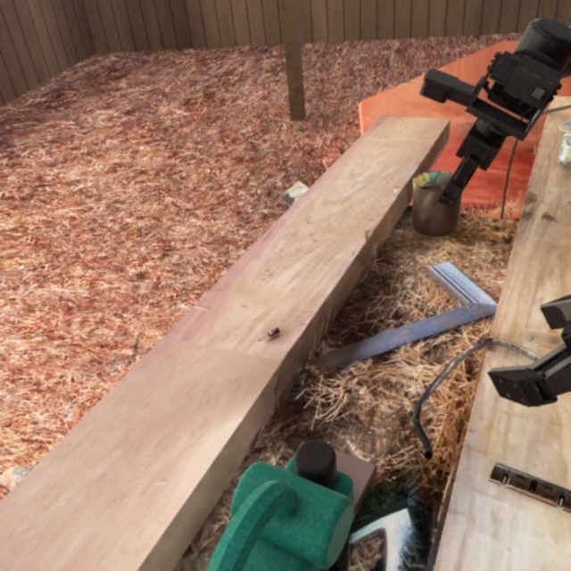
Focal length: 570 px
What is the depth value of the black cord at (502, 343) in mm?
Close to 726 millimetres.

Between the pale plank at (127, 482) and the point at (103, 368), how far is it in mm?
The distance is about 1508 millimetres.

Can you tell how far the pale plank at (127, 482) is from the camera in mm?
614 millimetres.

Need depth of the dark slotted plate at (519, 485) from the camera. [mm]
Estimated at 573 millimetres.

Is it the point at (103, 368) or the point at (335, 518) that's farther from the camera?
The point at (103, 368) is the farther one.

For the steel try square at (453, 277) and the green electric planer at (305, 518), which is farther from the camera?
The steel try square.

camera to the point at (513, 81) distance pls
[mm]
Looks like 799 millimetres.

